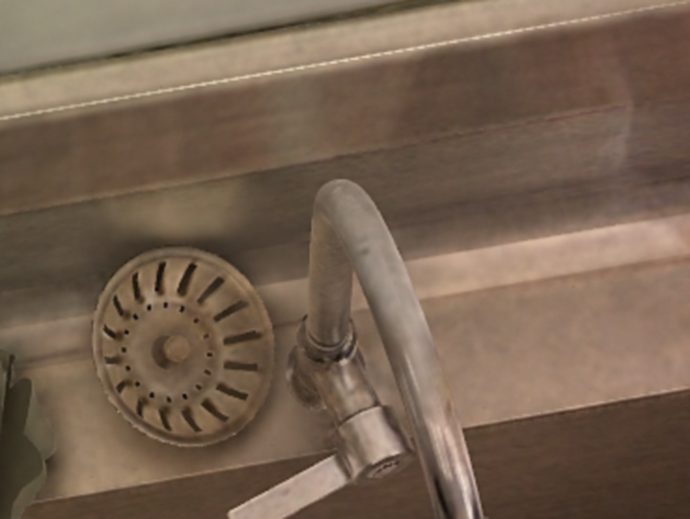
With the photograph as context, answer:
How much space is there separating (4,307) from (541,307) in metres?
0.219

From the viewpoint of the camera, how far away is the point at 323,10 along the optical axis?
168.6cm

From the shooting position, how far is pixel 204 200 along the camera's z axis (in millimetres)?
1726

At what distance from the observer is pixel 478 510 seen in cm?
148.9

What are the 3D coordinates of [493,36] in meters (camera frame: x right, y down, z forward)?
(0.057, -0.086, 1.684)

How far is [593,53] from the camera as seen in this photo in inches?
66.73

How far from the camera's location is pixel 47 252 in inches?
68.86

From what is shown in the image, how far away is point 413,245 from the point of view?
5.856ft

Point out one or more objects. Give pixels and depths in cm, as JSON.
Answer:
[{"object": "silver tap spout", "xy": [394, 301], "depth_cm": 148.2}]

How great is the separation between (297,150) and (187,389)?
0.410 feet

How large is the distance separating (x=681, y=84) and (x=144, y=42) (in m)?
0.212

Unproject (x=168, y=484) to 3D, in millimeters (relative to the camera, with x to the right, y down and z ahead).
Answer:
(-71, 91, 1769)

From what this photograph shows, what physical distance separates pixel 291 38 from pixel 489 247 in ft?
0.500

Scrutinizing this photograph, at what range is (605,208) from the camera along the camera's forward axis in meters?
1.789

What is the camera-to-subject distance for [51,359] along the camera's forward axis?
1781 millimetres
